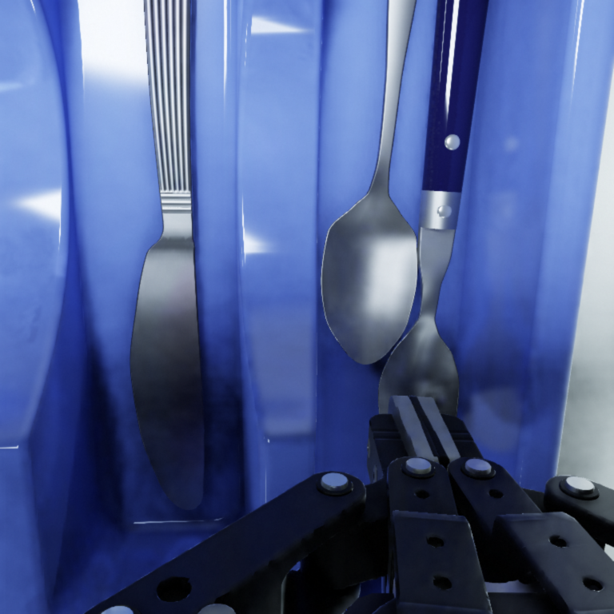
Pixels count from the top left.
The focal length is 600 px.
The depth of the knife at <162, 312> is 17.3 centimeters.
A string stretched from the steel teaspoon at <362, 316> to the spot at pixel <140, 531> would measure 10.0 centimeters.
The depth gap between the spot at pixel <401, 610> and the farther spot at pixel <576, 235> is 6.4 centimeters.
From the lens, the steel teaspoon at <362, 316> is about 17.7 centimeters away.
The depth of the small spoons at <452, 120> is 16.3 centimeters.
